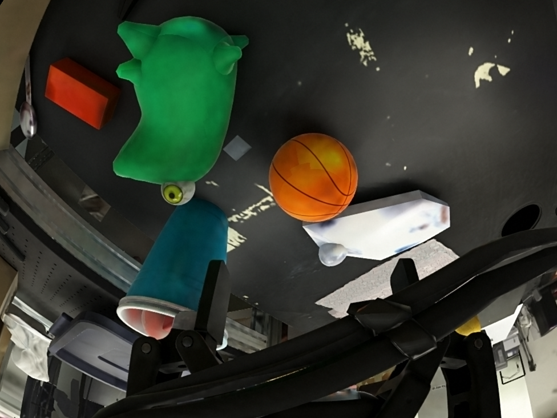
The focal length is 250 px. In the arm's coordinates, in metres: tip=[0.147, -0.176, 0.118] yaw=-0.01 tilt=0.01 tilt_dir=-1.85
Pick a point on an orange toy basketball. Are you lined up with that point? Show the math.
Orange toy basketball: at (297, 185)
Going straight down, the gripper lands at: (310, 208)
Offset right in the image ≈ -0.008 m
Offset up in the image ≈ 0.015 m
Image right, in the arm's axes = (cos(yaw), sin(yaw)) = (cos(-0.01), sin(-0.01)) = (1.000, -0.010)
Image up, in the arm's axes = (-sin(yaw), cos(yaw)) = (0.010, 1.000)
Move = offset right × image right + offset up × image up = -0.008 × (1.000, -0.010) + 0.015 × (0.010, 1.000) = (-0.008, 0.015) m
Goal = tip + move = (0.147, -0.176) + (-0.008, 0.015) = (0.139, -0.161) m
Length of the move = √((-0.008)² + 0.015²) = 0.017 m
Lined up (within 0.02 m)? 0.017 < 0.02, so yes
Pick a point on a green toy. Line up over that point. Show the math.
Green toy: at (168, 149)
Going straight down, the gripper lands at: (310, 208)
Offset right in the image ≈ -0.083 m
Offset up in the image ≈ 0.044 m
Image right, in the arm's axes = (cos(yaw), sin(yaw)) = (cos(-0.01), sin(-0.01)) = (1.000, -0.010)
Image up, in the arm's axes = (-sin(yaw), cos(yaw)) = (0.010, 1.000)
Move = offset right × image right + offset up × image up = -0.083 × (1.000, -0.010) + 0.044 × (0.010, 1.000) = (-0.083, 0.045) m
Goal = tip + move = (0.147, -0.176) + (-0.083, 0.045) = (0.064, -0.131) m
Length of the move = √((-0.083)² + 0.045²) = 0.094 m
Lined up before moving (within 0.02 m)? 0.094 ≥ 0.02, so no
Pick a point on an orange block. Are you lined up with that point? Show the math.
Orange block: at (64, 75)
Going straight down, the gripper lands at: (310, 208)
Offset right in the image ≈ -0.194 m
Offset up in the image ≈ 0.108 m
Image right, in the arm's axes = (cos(yaw), sin(yaw)) = (cos(-0.01), sin(-0.01)) = (1.000, -0.010)
Image up, in the arm's axes = (-sin(yaw), cos(yaw)) = (0.010, 1.000)
Move = offset right × image right + offset up × image up = -0.194 × (1.000, -0.010) + 0.108 × (0.010, 1.000) = (-0.193, 0.110) m
Goal = tip + move = (0.147, -0.176) + (-0.193, 0.110) = (-0.046, -0.066) m
Length of the move = √((-0.193)² + 0.110²) = 0.222 m
Lined up (within 0.02 m)? 0.222 ≥ 0.02, so no
